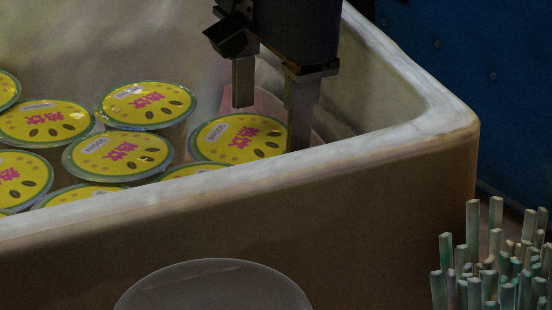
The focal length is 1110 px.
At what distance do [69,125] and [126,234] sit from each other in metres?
0.313

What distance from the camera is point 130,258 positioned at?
691mm

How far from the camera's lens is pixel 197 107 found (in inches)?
45.64

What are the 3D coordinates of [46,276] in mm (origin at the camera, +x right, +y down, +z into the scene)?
(-140, 74, 673)

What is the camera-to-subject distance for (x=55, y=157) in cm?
95.8

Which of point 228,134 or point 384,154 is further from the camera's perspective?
point 228,134

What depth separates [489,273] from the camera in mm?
661

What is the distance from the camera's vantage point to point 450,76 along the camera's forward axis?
1076mm

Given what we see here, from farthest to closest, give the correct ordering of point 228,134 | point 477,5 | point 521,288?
point 477,5, point 228,134, point 521,288

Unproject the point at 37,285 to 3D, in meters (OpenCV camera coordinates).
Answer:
(-0.145, 0.080, 0.673)

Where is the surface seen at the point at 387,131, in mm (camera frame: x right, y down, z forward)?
(76, -16, 758)

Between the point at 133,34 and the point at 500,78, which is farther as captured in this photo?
the point at 133,34

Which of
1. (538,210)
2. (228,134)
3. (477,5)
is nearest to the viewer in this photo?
(538,210)

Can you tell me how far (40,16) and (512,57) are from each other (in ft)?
1.443

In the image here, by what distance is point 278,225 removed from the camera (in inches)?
28.56

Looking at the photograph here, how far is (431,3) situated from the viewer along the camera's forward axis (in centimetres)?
106.3

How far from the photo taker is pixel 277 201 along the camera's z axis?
715 millimetres

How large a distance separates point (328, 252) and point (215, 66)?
43.4 cm

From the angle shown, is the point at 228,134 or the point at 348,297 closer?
the point at 348,297

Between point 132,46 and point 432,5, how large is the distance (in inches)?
11.65

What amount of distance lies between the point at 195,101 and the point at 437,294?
1.288 feet

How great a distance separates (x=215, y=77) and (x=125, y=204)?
47.9cm

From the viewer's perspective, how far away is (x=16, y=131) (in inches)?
37.71
